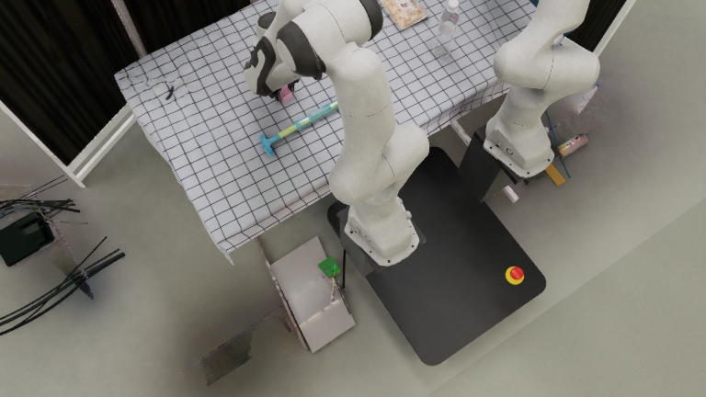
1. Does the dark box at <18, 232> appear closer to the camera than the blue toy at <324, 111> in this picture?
No.
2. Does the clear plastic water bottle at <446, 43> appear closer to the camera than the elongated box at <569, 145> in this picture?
Yes.
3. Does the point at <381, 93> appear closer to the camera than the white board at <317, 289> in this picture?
Yes.
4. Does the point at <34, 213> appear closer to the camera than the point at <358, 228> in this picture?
No.
